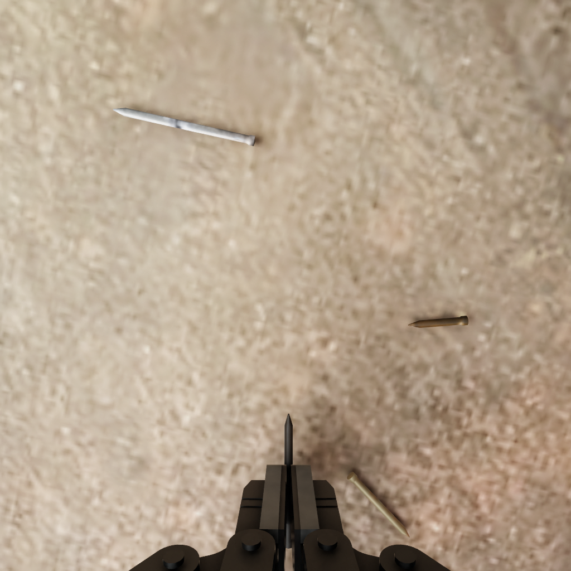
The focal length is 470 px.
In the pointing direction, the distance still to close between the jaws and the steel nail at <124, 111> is 0.018 meters.
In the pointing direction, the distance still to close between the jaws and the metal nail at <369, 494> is 0.018 meters.
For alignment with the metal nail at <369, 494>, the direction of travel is right.
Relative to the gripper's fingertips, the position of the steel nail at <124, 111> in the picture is higher.
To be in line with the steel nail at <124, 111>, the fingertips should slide 0.055 meters to the left.
